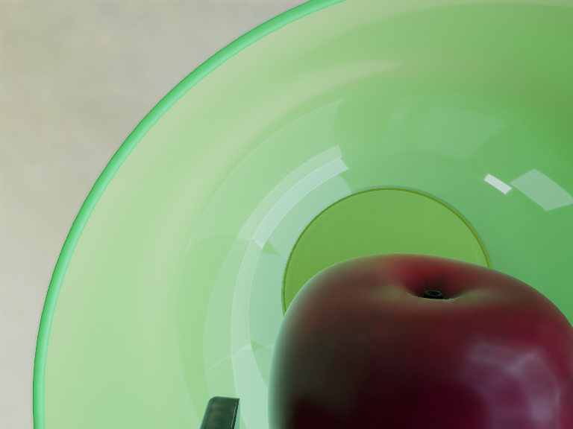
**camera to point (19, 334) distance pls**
20.7 centimeters

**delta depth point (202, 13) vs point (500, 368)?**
6.3 centimeters

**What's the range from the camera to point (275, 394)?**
15.3 centimeters

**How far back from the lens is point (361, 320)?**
14.1 centimeters

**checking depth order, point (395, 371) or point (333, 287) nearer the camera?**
point (395, 371)

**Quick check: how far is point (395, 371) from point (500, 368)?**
2.0 centimeters

